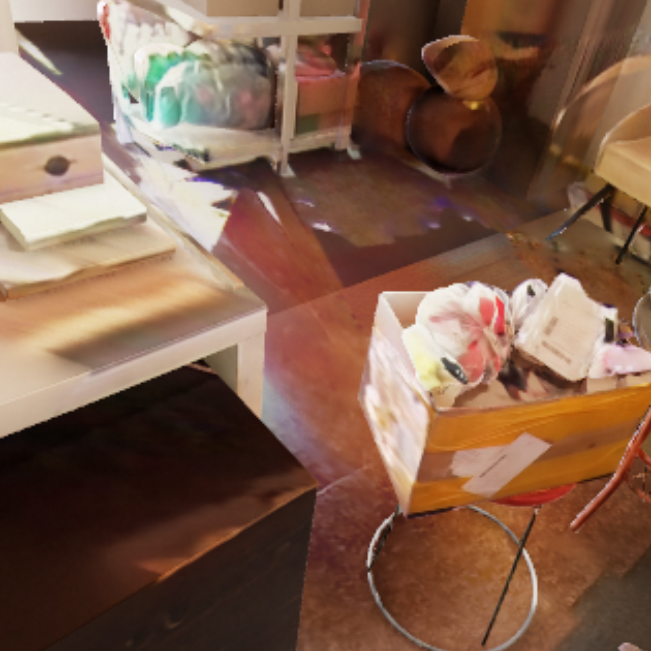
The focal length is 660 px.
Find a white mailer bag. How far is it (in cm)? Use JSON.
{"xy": [565, 350], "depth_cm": 100.5}
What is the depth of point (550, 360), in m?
0.99
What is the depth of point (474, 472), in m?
0.94
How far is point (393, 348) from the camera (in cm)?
95.8
